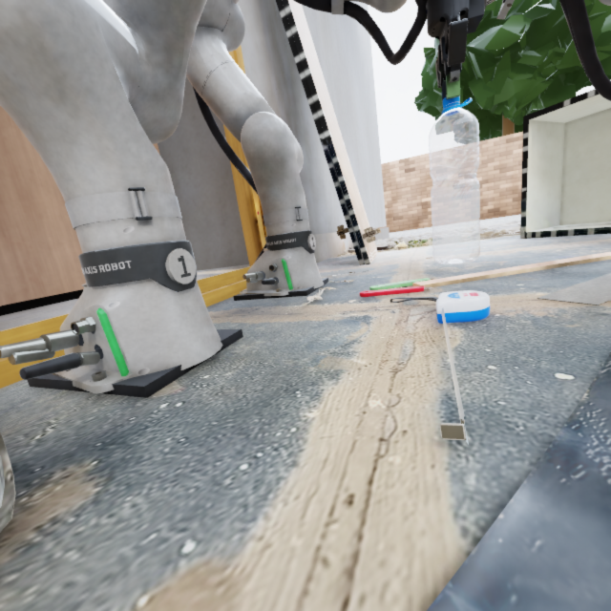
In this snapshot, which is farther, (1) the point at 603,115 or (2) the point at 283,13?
(1) the point at 603,115

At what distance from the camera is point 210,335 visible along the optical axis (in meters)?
0.37

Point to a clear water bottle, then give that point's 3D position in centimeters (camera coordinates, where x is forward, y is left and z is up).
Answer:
[463,145], at (55.8, -29.7, 30.1)

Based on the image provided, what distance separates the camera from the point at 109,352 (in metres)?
0.32

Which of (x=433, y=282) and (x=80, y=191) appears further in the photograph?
(x=433, y=282)

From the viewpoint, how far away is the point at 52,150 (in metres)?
0.27

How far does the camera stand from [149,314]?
318 mm

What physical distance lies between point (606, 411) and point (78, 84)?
44.8 cm

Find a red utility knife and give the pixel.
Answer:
[395, 290]

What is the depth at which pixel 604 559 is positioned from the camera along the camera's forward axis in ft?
0.34

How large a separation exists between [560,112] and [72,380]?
5.158ft

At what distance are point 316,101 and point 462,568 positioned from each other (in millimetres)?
1223

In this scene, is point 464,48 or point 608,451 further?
point 464,48

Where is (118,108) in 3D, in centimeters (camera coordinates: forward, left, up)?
(27.3, 17.2, 18.2)

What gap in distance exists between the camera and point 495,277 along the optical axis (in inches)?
22.85

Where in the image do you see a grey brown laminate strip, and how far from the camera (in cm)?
(597, 294), 38.7 cm

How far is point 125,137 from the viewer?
0.932ft

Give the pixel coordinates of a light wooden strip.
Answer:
(487, 273)

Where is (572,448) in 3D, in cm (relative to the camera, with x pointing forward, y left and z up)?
(15.4, -13.9, -7.4)

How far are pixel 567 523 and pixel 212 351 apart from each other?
33.0 cm

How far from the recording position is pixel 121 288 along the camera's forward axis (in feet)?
1.01
